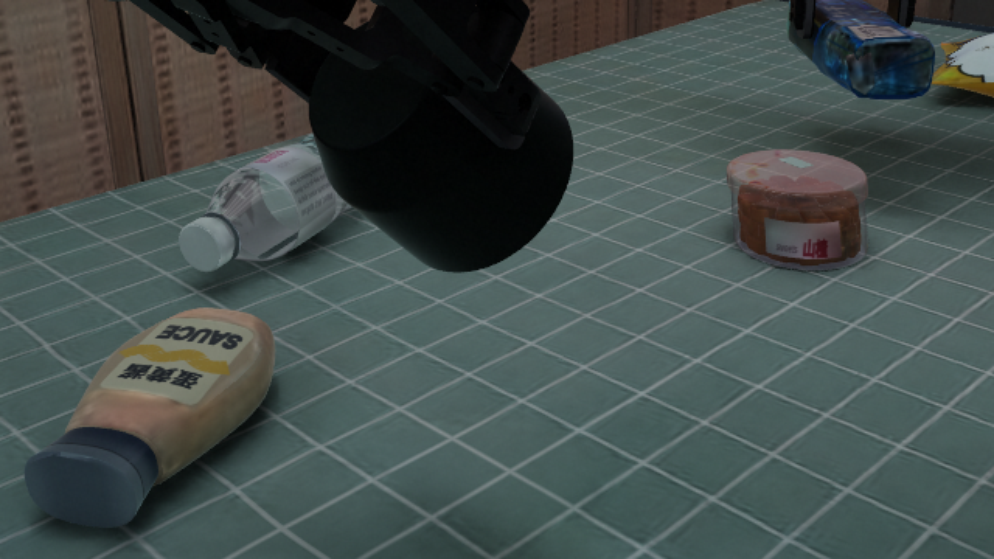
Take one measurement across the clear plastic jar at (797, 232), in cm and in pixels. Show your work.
Real span ≈ 8.4 cm
Opposite edges: (733, 229), (868, 237)
Span in pixels = √((868 − 733)² + (237 − 229)²) = 135 px
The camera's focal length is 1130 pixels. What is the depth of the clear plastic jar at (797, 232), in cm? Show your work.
Depth = focal length × real span / span in pixels = 1130 × 8.4 / 135 = 70.3 cm
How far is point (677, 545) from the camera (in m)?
0.463
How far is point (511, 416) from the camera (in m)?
0.555
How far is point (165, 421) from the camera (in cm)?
49.2
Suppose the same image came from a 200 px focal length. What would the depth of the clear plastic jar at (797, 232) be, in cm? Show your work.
Depth = focal length × real span / span in pixels = 200 × 8.4 / 135 = 12.4 cm
